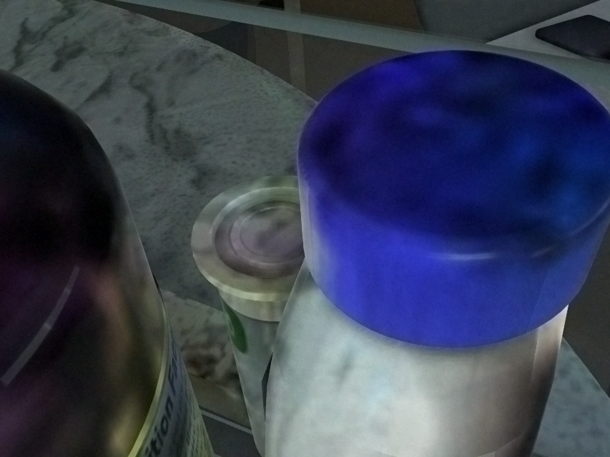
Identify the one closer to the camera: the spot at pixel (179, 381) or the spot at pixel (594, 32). spot at pixel (179, 381)
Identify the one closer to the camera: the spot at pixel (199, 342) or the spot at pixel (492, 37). spot at pixel (199, 342)
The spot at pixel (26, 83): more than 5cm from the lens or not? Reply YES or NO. YES
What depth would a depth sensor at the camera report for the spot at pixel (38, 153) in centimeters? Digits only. 7.7
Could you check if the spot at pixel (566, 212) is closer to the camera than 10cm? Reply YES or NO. YES
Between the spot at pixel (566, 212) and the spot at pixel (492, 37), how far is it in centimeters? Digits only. 86.0
